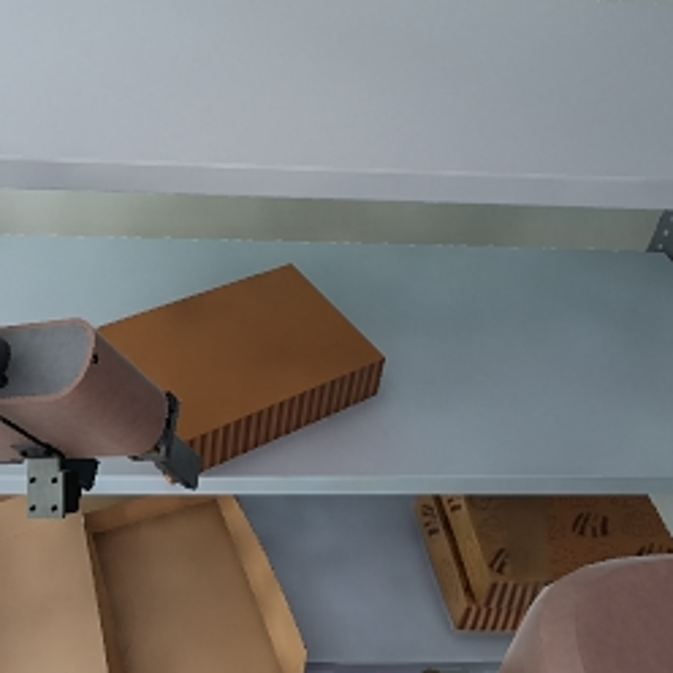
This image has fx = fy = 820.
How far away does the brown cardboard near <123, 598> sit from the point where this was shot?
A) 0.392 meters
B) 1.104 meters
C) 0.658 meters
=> B
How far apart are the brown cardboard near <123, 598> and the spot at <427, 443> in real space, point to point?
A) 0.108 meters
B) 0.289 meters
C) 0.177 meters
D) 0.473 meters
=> D
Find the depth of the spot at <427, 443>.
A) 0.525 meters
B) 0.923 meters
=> B
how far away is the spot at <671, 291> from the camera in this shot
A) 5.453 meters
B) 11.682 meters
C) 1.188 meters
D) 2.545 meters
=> C
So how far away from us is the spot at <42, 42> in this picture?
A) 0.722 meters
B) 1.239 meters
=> A
